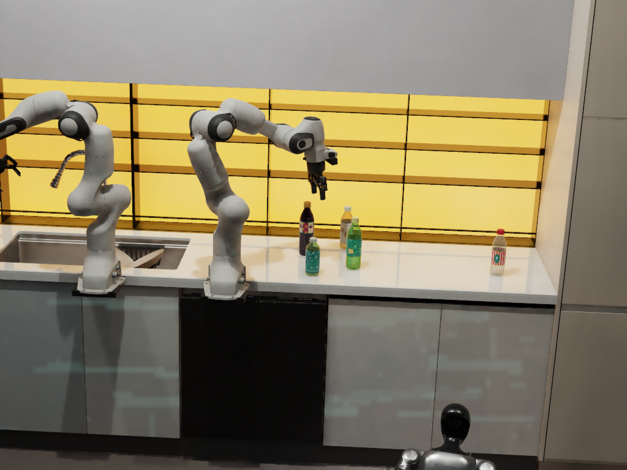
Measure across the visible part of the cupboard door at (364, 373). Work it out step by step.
Real span: about 45.3 cm
Opposite edges: (325, 371), (435, 377)
Apparent span = sqrt((435 - 325)^2 + (377 - 371)^2) = 110 px
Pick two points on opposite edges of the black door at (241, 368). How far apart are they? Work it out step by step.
Real span: about 58.8 cm
Opposite edges: (181, 366), (323, 371)
Apparent span = sqrt((323 - 181)^2 + (371 - 366)^2) = 142 px
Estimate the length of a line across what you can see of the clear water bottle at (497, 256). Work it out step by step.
Real span: about 19.9 cm
Opposite edges: (496, 275), (501, 228)
Apparent span = sqrt((501 - 496)^2 + (275 - 228)^2) = 47 px
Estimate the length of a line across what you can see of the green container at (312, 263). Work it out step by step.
Real span: about 13.9 cm
Opposite edges: (312, 275), (313, 242)
Apparent span = sqrt((313 - 312)^2 + (275 - 242)^2) = 33 px
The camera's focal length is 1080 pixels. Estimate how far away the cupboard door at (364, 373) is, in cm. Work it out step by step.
Depth = focal length * real span / apparent span = 1080 * 45.3 / 110 = 444.8 cm
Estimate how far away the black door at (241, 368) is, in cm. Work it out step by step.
Depth = focal length * real span / apparent span = 1080 * 58.8 / 142 = 447.2 cm
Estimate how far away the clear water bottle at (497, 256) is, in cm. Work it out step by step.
Depth = focal length * real span / apparent span = 1080 * 19.9 / 47 = 457.3 cm
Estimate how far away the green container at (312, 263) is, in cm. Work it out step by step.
Depth = focal length * real span / apparent span = 1080 * 13.9 / 33 = 454.9 cm
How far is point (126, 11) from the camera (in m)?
4.31
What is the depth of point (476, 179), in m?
4.87
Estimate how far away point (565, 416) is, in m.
4.47
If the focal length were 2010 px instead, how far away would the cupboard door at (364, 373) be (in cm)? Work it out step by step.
Depth = focal length * real span / apparent span = 2010 * 45.3 / 110 = 827.8 cm
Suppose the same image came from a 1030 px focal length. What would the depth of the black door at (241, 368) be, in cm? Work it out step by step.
Depth = focal length * real span / apparent span = 1030 * 58.8 / 142 = 426.5 cm
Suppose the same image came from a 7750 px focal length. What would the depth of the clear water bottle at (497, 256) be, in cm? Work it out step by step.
Depth = focal length * real span / apparent span = 7750 * 19.9 / 47 = 3281.4 cm
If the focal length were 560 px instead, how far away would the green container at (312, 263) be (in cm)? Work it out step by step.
Depth = focal length * real span / apparent span = 560 * 13.9 / 33 = 235.9 cm
